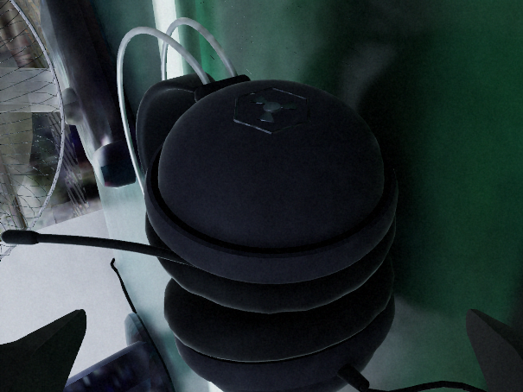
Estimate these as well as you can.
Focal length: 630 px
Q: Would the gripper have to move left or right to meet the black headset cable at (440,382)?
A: The answer is right.
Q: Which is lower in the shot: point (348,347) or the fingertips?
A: Point (348,347) is lower in the shot.
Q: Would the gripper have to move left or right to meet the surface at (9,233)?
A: The answer is left.
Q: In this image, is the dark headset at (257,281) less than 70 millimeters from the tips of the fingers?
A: yes
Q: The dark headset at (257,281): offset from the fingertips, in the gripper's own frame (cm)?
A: The gripper should go 0.7 centimeters left, 1.1 centimeters down and 3.6 centimeters forward.
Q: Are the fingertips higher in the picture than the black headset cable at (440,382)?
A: Yes.
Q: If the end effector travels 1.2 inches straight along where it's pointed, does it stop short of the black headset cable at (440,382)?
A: yes
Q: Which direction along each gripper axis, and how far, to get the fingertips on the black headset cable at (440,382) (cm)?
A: The fingertips will meet the black headset cable at (440,382) after a gripper-frame move of 6.4 centimeters right, 5.9 centimeters down and 4.6 centimeters forward.
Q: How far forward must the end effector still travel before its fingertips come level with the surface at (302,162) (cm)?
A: It's 4.4 centimeters.
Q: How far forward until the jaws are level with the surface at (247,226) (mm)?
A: 36 millimeters from the fingertips.
